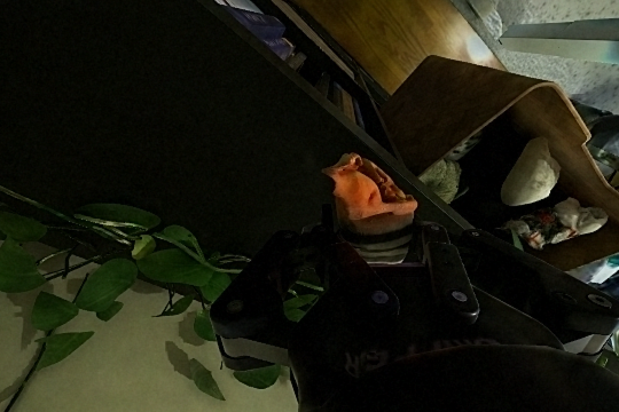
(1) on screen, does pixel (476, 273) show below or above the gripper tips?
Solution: Pixel (476, 273) appears below the gripper tips in the frame.
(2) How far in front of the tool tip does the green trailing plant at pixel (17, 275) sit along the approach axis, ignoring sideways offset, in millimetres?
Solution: Estimated 11 millimetres.
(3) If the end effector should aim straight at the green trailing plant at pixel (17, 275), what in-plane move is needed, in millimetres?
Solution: The offset is 320 millimetres to the left and 70 millimetres down.
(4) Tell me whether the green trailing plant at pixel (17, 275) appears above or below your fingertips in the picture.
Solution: In the picture, the green trailing plant at pixel (17, 275) is below the fingertips.
